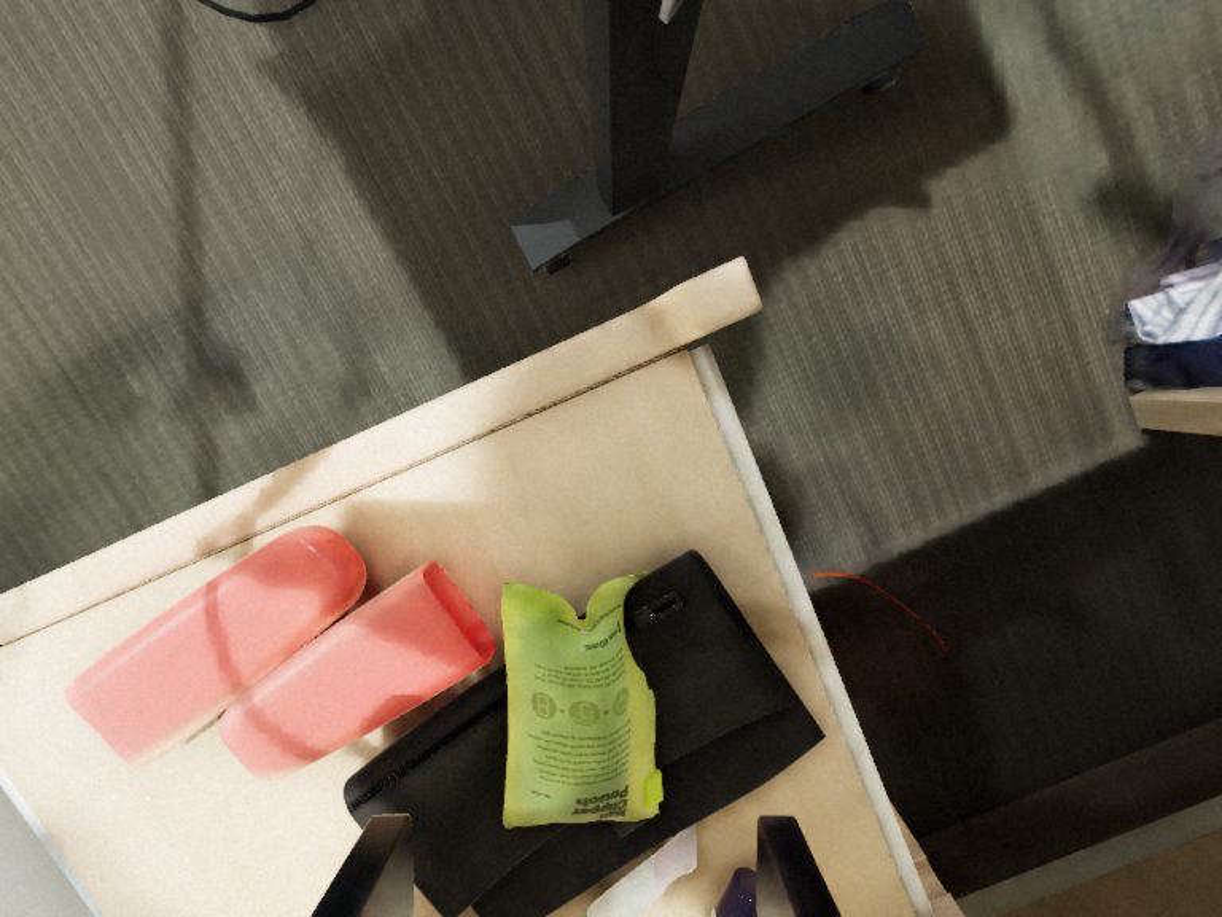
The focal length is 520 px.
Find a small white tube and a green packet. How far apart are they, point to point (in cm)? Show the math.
Small white tube: at (632, 893), depth ≈ 21.3 cm
Green packet: at (572, 675), depth ≈ 17.6 cm
Offset in the image plane ≈ 10.6 cm
Depth offset = 21.3 − 17.6 = 3.7 cm
Total distance = √(offset in the image plane² + depth offset²) = √(10.6² + 3.7²) = 11.2 cm
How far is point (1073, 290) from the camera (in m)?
0.86
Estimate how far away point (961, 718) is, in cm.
97.4
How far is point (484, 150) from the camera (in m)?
0.82
